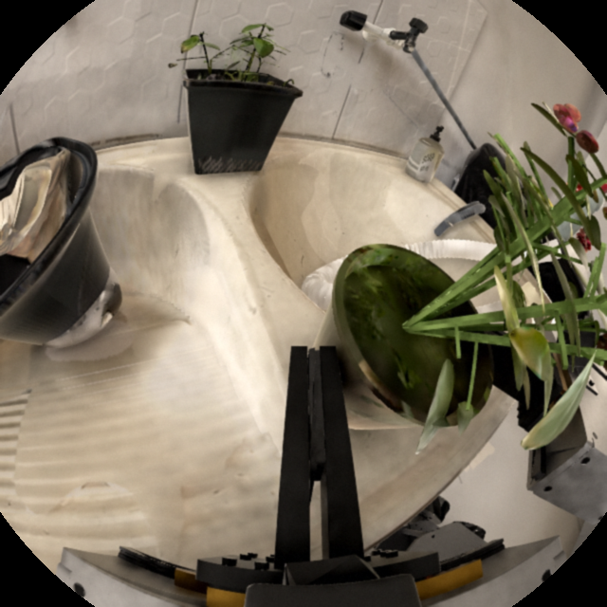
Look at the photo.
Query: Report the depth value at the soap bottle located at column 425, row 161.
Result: About 0.485 m
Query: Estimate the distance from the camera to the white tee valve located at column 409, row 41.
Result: About 0.210 m
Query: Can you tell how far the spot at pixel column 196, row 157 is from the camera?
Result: About 0.269 m
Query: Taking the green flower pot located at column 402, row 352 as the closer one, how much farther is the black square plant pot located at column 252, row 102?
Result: About 0.118 m
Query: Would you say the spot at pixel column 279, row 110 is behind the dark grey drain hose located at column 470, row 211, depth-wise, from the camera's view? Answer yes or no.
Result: No
